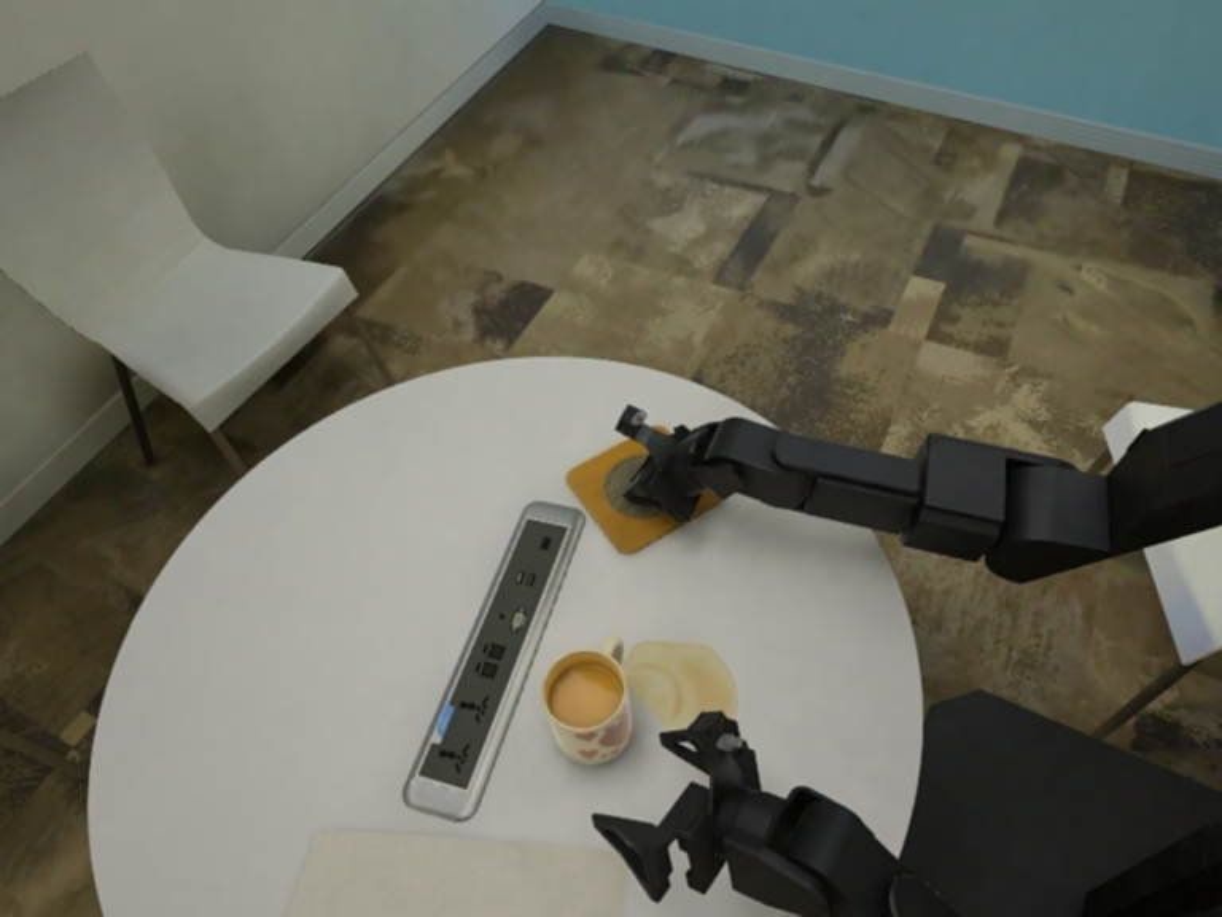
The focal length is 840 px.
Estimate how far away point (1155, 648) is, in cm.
161.6
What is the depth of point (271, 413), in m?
2.188
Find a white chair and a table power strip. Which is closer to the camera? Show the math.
White chair: pixel (214, 325), depth ≈ 176.3 cm
Table power strip: pixel (540, 556), depth ≈ 99.5 cm
Compare the depths: 99.5 < 176.3
Answer: table power strip
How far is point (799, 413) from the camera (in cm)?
205.0
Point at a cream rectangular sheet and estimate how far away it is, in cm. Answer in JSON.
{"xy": [336, 847], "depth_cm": 81.0}
